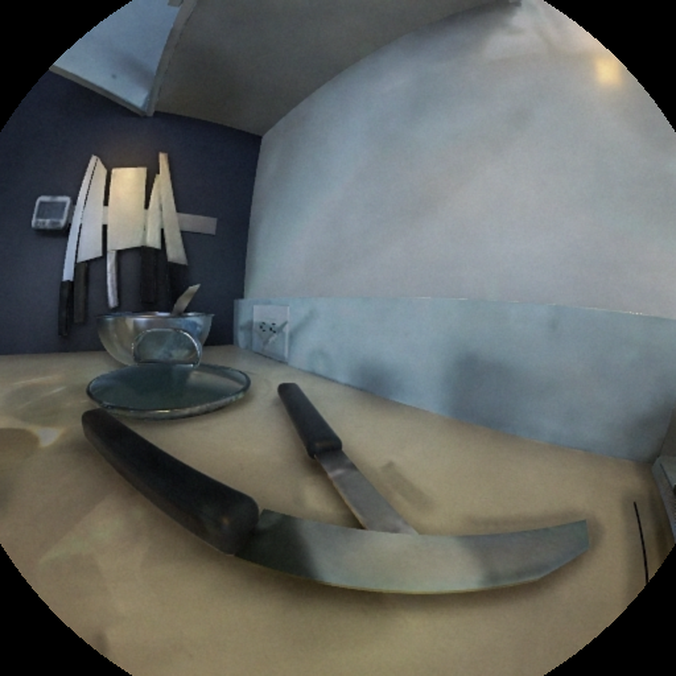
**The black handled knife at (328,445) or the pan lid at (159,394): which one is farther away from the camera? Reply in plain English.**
Of the black handled knife at (328,445) and the pan lid at (159,394), the one with the larger depth is the pan lid.

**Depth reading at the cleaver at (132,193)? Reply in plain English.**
The cleaver at (132,193) has a depth from the camera of 36.7 cm.

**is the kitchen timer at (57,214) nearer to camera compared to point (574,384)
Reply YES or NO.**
NO

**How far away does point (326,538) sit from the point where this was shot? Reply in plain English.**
The distance between the camera and point (326,538) comes out to 7.4 cm.

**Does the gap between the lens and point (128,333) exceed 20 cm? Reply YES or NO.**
YES

